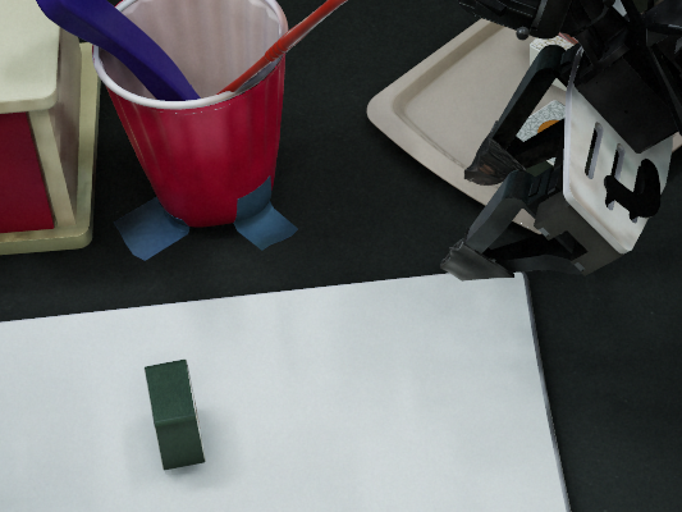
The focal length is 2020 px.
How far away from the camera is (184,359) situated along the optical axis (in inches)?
39.43

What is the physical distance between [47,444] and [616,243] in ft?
0.966

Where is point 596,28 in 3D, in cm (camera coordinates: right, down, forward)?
(11.3, -10.0, 88.9)

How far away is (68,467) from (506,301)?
23.3 centimetres

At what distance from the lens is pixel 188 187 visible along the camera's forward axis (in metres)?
1.031

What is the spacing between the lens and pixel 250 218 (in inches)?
41.94

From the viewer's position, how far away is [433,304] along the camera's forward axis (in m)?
1.016

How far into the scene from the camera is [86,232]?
106.0 centimetres

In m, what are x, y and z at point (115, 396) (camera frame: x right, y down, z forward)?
(-0.110, 0.069, 0.988)

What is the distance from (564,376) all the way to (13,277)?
0.293 m

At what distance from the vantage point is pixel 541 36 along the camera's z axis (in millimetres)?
874

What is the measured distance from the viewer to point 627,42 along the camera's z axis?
878 millimetres

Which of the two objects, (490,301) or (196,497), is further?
(490,301)

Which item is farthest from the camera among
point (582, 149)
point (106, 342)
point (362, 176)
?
point (362, 176)

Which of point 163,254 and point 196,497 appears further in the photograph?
point 163,254

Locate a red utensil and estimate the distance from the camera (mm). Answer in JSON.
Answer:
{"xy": [305, 28], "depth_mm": 912}

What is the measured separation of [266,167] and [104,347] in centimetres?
12.7

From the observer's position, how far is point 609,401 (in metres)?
0.976
